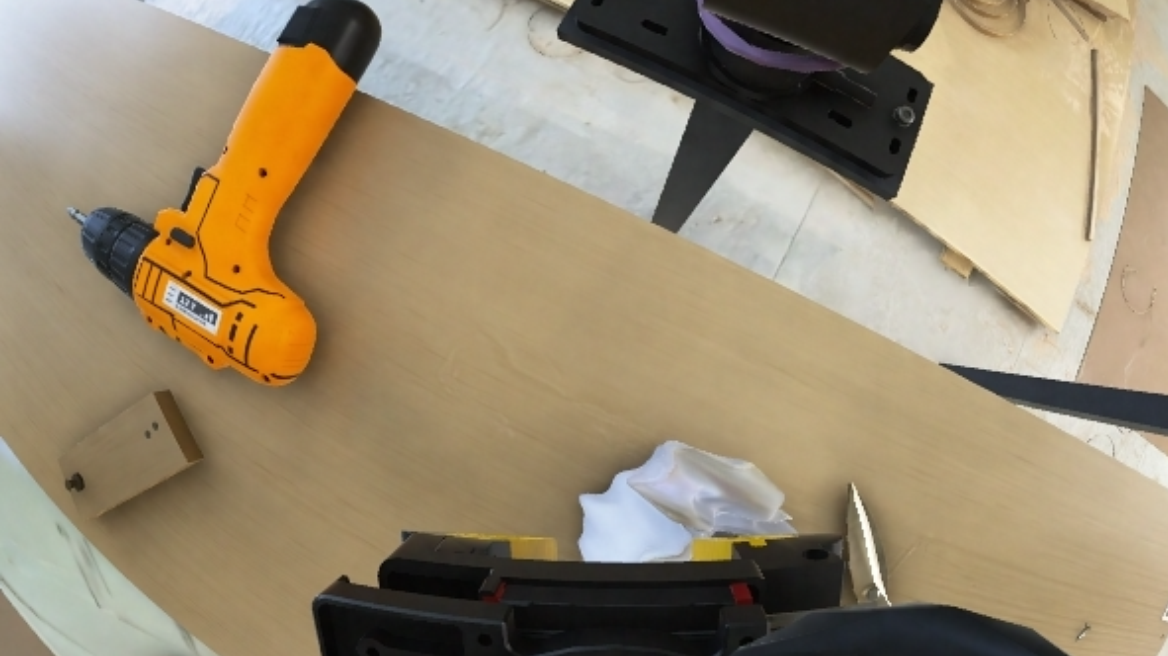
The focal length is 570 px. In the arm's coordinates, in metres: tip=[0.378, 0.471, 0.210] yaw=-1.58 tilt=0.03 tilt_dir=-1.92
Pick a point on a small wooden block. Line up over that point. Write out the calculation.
Small wooden block: at (153, 429)
Spot straight below the gripper: (621, 469)
Gap right in the image ≈ -0.287 m
Gap up in the image ≈ 0.003 m
Image right, in the arm's axes = (cos(yaw), sin(yaw)) = (cos(-1.58), sin(-1.58)) = (-0.009, -1.000)
Image up, in the arm's axes = (-sin(yaw), cos(yaw)) = (1.000, -0.009)
Move = gap right × image right + gap up × image up = -0.287 × (-0.009, -1.000) + 0.003 × (1.000, -0.009) = (0.006, 0.287) m
Goal = tip + move = (0.378, 0.471) + (0.006, 0.287) = (0.384, 0.758) m
Length of the move = √(0.006² + 0.287²) = 0.287 m
Lined up to begin with (within 0.02 m)? 0.287 ≥ 0.02, so no
